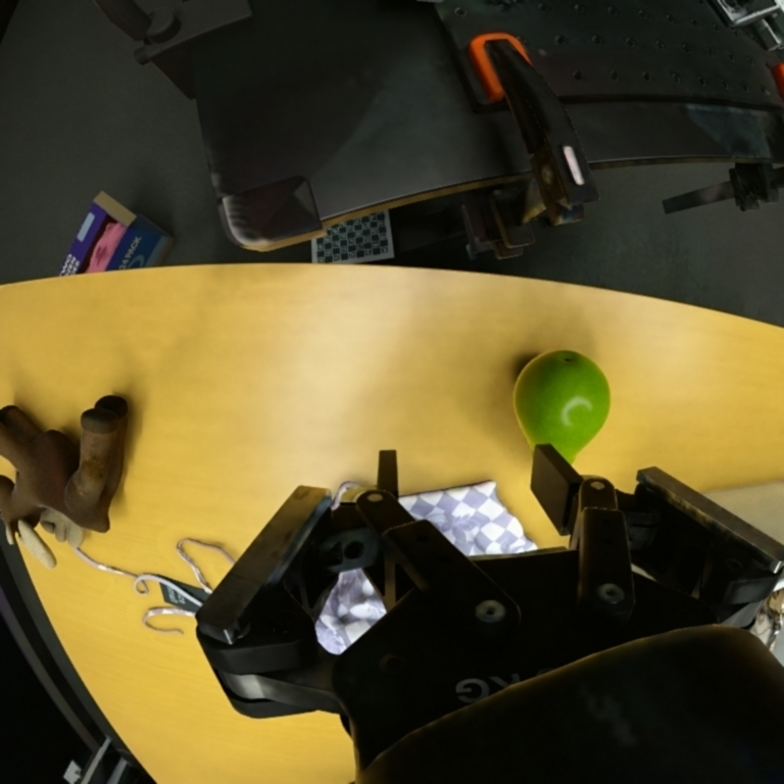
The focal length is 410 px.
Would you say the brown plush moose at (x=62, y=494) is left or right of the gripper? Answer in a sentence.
To reach the brown plush moose at (x=62, y=494), the hand has to go left.

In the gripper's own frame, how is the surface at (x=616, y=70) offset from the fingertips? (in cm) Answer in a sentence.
In the end effector's frame, the offset from the fingertips to the surface at (x=616, y=70) is 9.5cm right, 20.8cm up and 4.1cm forward.

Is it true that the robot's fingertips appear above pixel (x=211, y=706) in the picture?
Yes.

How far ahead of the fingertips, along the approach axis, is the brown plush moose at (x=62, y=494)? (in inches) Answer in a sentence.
The forward distance from the fingertips along the gripper's axis to the brown plush moose at (x=62, y=494) is 2.8in.

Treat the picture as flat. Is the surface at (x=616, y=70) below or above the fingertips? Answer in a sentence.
The surface at (x=616, y=70) appears above the fingertips in the picture.

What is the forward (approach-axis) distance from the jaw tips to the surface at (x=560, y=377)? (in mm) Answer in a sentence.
Measured along the approach axis, the fingertips are short of the surface at (x=560, y=377) by 71mm.

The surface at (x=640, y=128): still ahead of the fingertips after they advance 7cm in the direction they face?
no

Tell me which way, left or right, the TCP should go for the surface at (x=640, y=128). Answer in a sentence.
Aligning the TCP with the surface at (x=640, y=128) requires a shift to the right.

